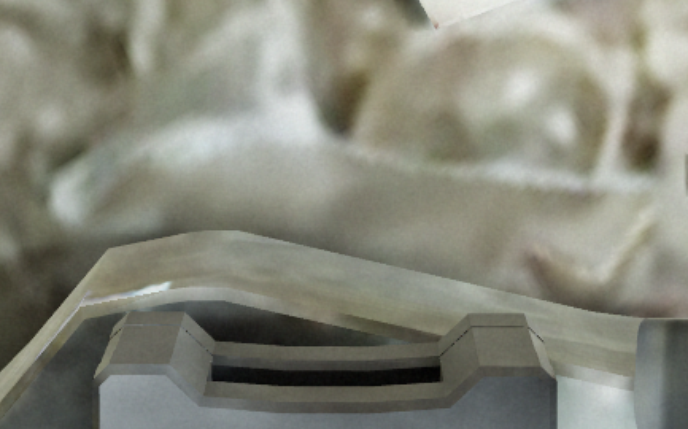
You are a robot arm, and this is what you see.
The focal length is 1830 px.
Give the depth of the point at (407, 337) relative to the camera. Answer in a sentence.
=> In camera coordinates, the point at (407, 337) has a depth of 8 inches.
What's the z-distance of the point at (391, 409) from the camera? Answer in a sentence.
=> By my estimate, the point at (391, 409) is 6 inches from the camera.
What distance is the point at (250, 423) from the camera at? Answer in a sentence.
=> The point at (250, 423) appears at a camera distance of 6 inches.
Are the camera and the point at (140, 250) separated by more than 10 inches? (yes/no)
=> No.
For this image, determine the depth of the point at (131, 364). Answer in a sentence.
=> Measured from the camera, the point at (131, 364) is 6 inches away.
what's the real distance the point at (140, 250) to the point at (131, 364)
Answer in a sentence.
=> The actual distance between the point at (140, 250) and the point at (131, 364) is close to 2 inches.
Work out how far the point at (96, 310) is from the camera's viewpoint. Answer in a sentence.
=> The depth at the point at (96, 310) is 8 inches.
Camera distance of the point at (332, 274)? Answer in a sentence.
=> Relative to the camera, the point at (332, 274) sits at a depth of 8 inches.
